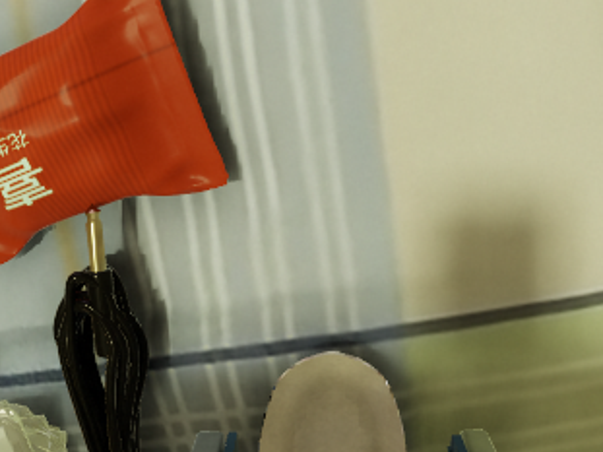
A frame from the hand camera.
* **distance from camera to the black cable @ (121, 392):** 14.0cm
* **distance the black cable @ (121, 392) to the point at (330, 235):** 5.8cm
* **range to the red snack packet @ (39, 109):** 12.4cm
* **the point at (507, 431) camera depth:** 15.8cm
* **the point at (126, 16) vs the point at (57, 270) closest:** the point at (126, 16)
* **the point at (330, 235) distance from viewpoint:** 14.8cm
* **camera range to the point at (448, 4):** 13.6cm
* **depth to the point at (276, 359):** 15.5cm
